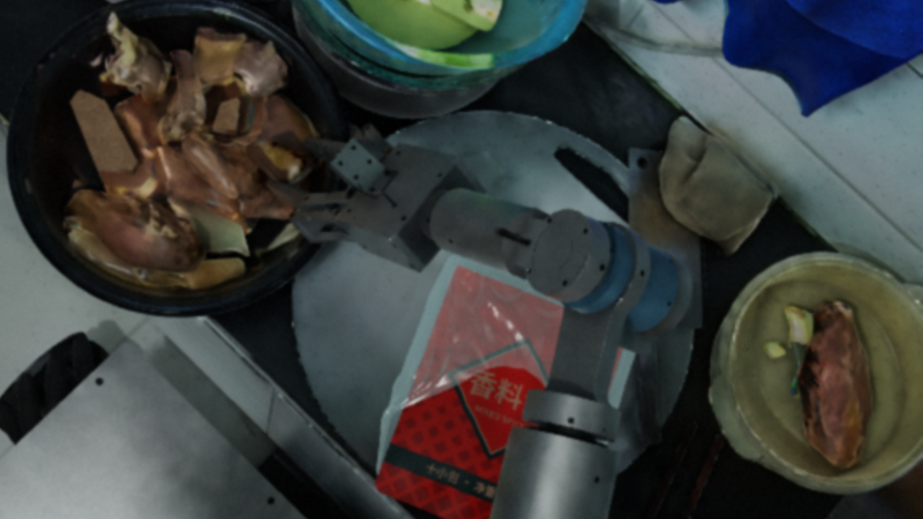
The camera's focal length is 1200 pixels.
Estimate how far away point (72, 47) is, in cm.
105.9
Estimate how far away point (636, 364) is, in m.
1.116
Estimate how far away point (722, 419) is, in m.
1.050
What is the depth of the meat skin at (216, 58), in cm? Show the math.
Physical span ≈ 4.1 cm
Edges: (191, 55), (234, 61)
Apparent span = √((234 − 191)² + (61 − 55)²) = 43 px
Distance from the camera = focal length × physical span / apparent span = 1200 × 4.1 / 43 = 114.4 cm
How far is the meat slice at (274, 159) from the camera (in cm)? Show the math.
Physical span ≈ 6.0 cm
Edges: (246, 147), (307, 174)
Apparent span = √((307 − 246)² + (174 − 147)²) = 67 px
Distance from the camera = focal length × physical span / apparent span = 1200 × 6.0 / 67 = 107.5 cm
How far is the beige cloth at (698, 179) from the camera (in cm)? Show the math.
Physical span ≈ 10.8 cm
Edges: (665, 155), (757, 222)
Apparent span = √((757 − 665)² + (222 − 155)²) = 114 px
Distance from the camera = focal length × physical span / apparent span = 1200 × 10.8 / 114 = 113.7 cm
